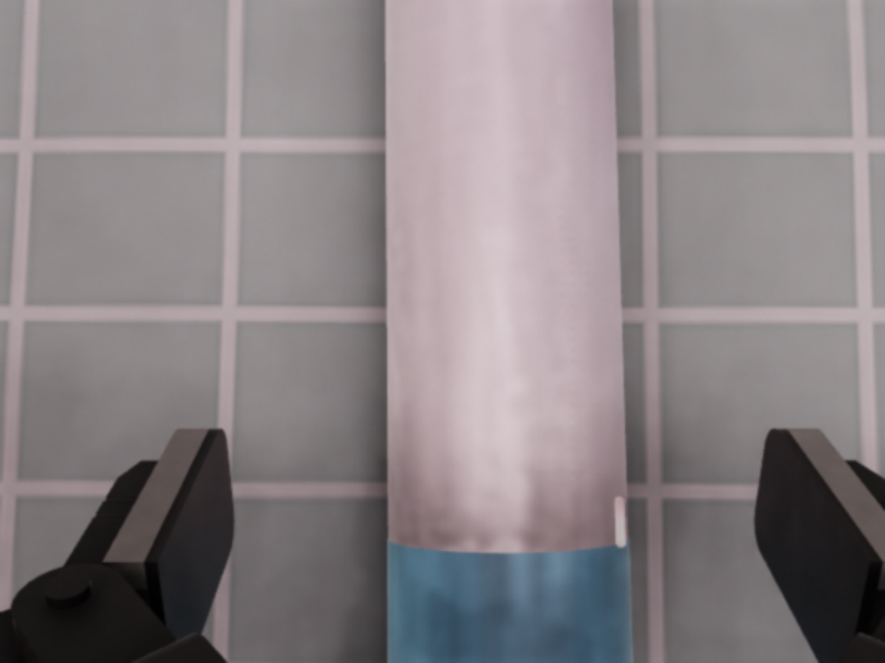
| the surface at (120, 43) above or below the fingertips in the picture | above |
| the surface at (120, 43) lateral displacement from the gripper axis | left 8.2 centimeters |
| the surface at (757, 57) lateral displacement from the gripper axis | right 6.3 centimeters |
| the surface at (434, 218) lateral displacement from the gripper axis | left 1.0 centimeters |
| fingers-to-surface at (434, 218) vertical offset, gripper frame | up 3.5 centimeters |
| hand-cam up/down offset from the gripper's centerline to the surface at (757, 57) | up 5.7 centimeters |
